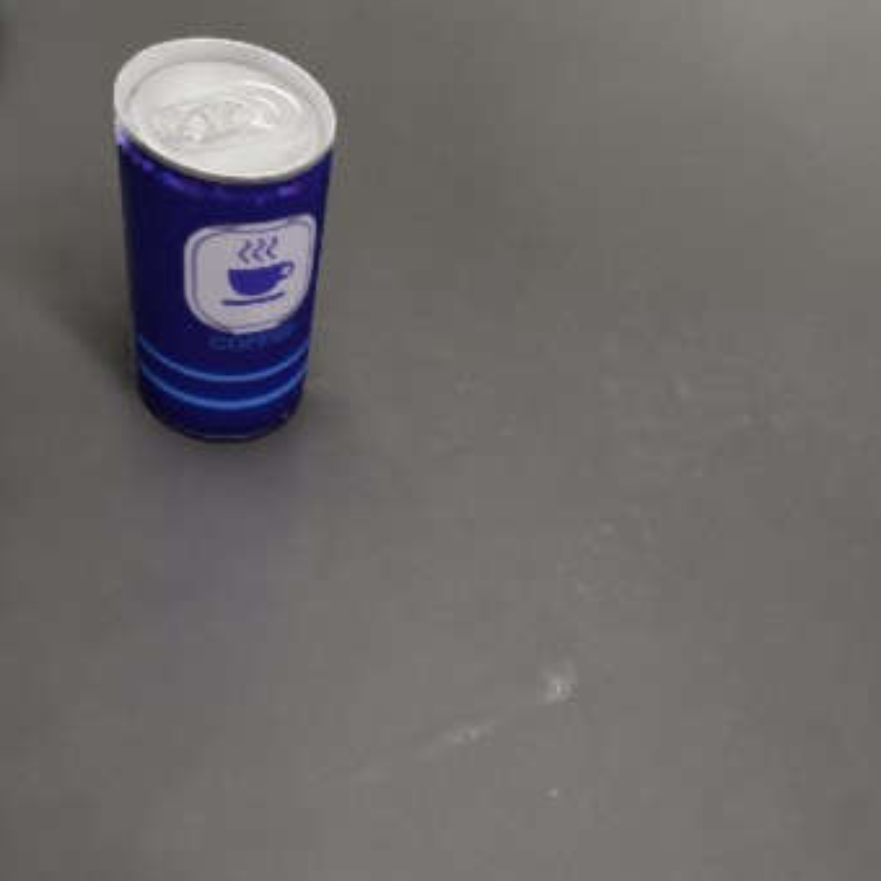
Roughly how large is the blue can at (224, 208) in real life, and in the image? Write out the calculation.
Actual size ≈ 11.4 cm
Endpoints: (224, 39), (224, 443)
Size in the image = 443 - 39 = 404 px
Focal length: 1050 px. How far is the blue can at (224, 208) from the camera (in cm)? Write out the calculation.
Depth = focal length * actual size / size in the image = 1050 * 11.4 / 404 = 29.6 cm
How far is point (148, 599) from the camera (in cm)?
29.5
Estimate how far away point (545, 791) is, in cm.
29.7
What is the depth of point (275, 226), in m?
0.263
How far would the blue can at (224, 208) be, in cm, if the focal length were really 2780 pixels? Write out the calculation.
Depth = focal length * actual size / size in the image = 2780 * 11.4 / 404 = 78.4 cm
